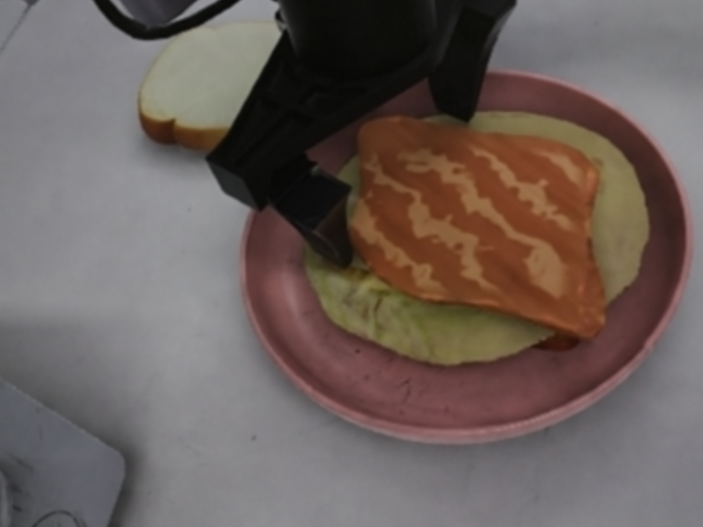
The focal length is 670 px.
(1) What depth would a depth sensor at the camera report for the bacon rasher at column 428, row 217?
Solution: 32.4cm
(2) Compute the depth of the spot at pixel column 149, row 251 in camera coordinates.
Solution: 39.5cm
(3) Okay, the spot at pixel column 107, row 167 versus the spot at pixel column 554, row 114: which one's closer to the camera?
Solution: The spot at pixel column 554, row 114
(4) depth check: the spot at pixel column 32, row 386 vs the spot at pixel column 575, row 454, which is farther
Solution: The spot at pixel column 32, row 386
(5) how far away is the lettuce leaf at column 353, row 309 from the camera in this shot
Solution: 31.2cm
